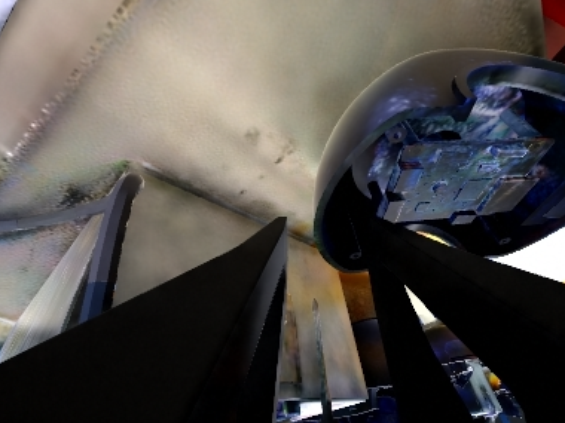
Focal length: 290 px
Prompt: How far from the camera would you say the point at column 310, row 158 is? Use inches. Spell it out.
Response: five inches

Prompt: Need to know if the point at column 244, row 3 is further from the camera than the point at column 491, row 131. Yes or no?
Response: no

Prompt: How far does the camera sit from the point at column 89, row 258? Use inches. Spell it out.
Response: four inches

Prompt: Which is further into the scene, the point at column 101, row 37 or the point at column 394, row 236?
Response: the point at column 101, row 37

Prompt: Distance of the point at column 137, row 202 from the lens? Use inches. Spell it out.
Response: four inches

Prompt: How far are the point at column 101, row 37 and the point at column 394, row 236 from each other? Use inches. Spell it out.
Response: four inches

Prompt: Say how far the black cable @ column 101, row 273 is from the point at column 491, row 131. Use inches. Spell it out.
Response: five inches

